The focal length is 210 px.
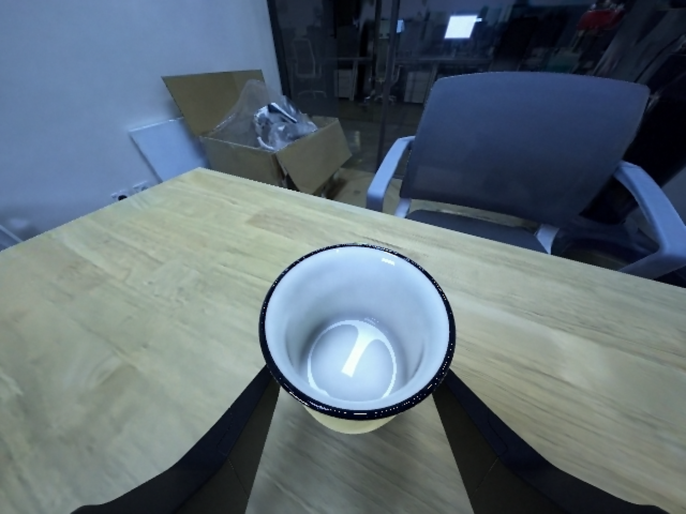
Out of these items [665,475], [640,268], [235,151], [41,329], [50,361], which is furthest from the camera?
[235,151]

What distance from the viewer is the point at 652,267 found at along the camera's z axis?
0.399m

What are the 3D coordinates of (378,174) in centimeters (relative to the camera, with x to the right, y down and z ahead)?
(9.3, -21.6, 55.8)

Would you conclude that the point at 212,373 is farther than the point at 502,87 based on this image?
No

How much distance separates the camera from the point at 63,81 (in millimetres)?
871

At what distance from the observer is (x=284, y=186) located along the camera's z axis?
122.1 centimetres

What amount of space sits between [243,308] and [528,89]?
31.73 inches

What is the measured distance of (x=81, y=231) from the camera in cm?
32.5

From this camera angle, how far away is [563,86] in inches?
20.22

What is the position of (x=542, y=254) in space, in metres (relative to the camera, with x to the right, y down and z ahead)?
(0.260, -0.003, 0.279)

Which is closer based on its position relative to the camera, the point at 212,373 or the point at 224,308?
the point at 212,373

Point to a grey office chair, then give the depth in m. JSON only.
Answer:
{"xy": [509, 121], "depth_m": 0.567}

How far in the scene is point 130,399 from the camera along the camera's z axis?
0.555ft

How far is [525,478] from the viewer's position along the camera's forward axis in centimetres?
6.5

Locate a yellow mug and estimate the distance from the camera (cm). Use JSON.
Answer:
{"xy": [368, 303], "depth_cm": 17.5}

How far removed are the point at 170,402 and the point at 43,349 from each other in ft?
0.486

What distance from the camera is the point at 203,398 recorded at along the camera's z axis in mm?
169

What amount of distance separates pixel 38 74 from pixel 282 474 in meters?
1.552
